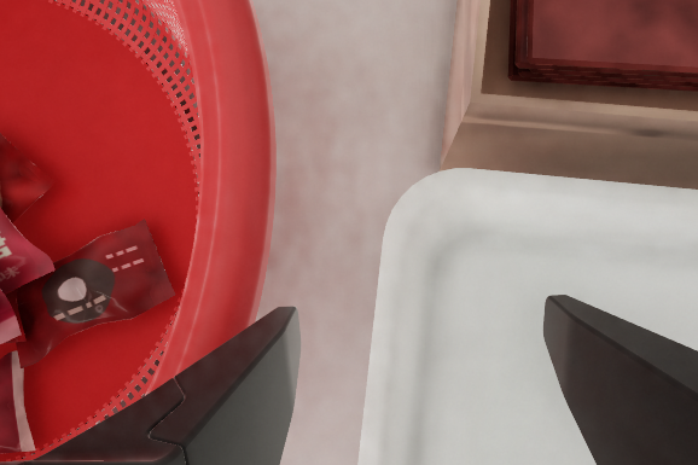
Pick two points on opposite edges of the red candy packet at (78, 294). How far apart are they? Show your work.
True size ≈ 6.7 cm
Edge pixels: (21, 321), (160, 257)
Size in the image = √((160 - 21)² + (321 - 257)²) = 153 px
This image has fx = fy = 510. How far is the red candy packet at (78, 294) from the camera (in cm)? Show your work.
Depth = focal length · true size / size in the image = 510 · 6.7 / 153 = 22.3 cm
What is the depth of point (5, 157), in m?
0.23
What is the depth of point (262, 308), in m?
0.24
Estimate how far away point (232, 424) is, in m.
0.07
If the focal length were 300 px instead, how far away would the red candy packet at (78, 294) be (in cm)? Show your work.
Depth = focal length · true size / size in the image = 300 · 6.7 / 153 = 13.1 cm
